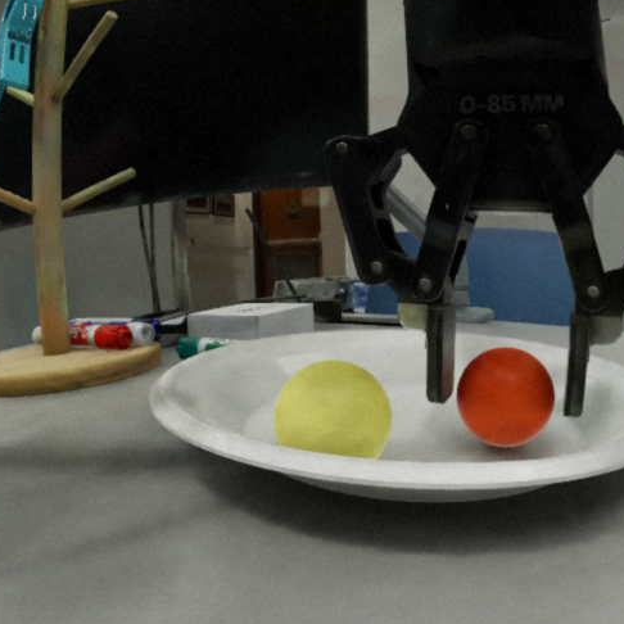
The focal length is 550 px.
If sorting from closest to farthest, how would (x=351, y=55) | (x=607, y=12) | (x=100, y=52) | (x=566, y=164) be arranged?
(x=566, y=164), (x=607, y=12), (x=351, y=55), (x=100, y=52)

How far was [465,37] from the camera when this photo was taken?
157 mm

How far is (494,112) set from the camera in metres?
0.179

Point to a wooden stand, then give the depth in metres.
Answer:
[12,379], 0.322 metres

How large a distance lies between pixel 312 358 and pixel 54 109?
0.934 feet

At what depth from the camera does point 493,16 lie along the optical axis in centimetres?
15.1

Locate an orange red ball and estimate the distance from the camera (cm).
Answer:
[501,399], 18.6 cm

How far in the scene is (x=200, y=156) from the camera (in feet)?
2.178

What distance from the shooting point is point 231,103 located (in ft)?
2.094

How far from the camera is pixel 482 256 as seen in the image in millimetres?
1105

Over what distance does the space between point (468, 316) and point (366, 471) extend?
0.531 metres

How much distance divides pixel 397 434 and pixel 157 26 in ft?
2.191

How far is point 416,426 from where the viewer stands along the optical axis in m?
0.233

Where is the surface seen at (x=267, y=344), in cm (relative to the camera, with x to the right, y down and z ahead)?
(-2.5, 1.8, 30.7)

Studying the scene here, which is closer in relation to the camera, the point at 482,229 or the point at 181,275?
the point at 482,229

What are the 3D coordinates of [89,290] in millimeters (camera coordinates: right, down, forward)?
(-545, -66, 1269)

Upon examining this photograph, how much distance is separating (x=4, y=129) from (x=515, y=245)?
0.983 metres

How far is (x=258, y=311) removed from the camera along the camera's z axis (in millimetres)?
477

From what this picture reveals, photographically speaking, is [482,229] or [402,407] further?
[482,229]
